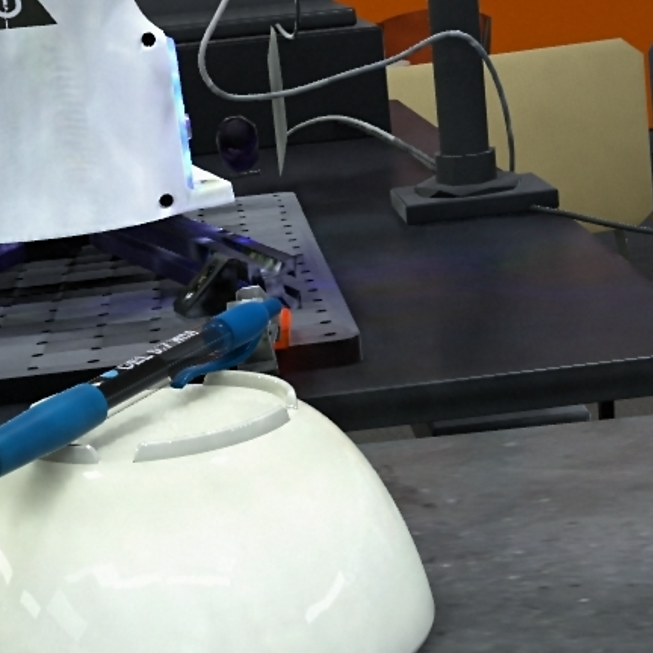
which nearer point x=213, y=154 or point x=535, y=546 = point x=535, y=546
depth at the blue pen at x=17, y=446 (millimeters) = 406
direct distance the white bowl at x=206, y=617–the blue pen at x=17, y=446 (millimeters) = 57
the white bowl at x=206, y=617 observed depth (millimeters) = 407
